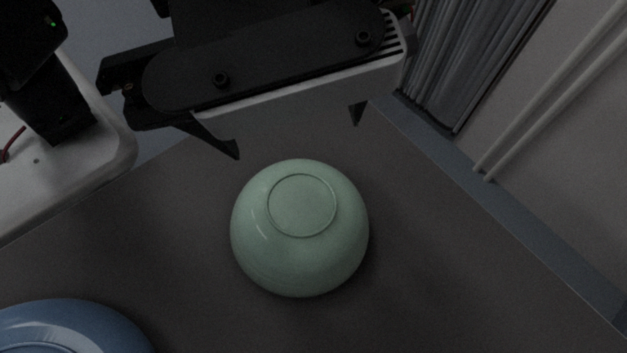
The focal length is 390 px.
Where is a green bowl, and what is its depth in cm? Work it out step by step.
Pixel: (286, 229)
Endpoints: (299, 158), (299, 297)
Size in the image = 297 − 158 = 139 px
Actual size ≈ 12.3 cm
Depth = focal length × actual size / size in the image = 390 × 12.3 / 139 = 34.5 cm
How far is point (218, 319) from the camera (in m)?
0.338
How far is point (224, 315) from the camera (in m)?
0.340
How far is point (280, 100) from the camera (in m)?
0.126
